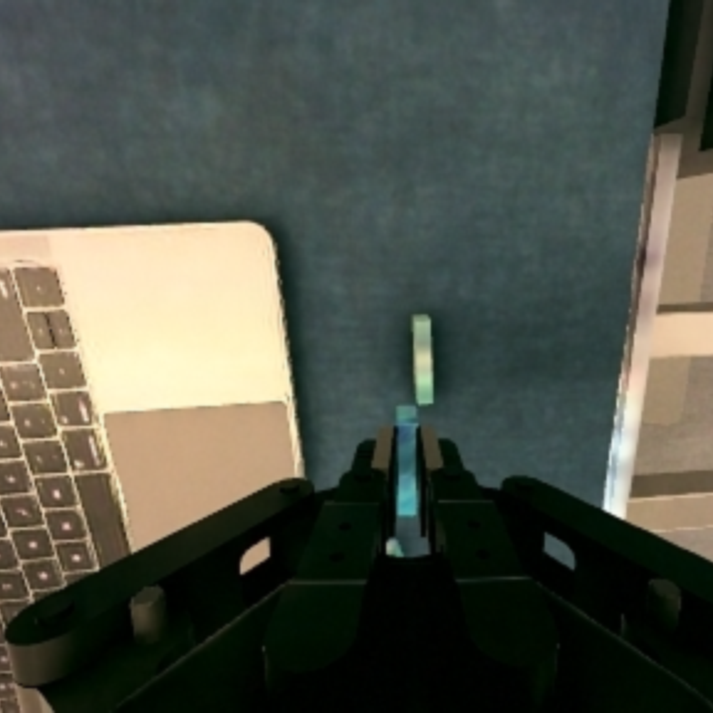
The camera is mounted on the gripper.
[INFO] end effector line-up move for the mottled pale block at x=419, y=367: 0.7 cm right / 2.0 cm up
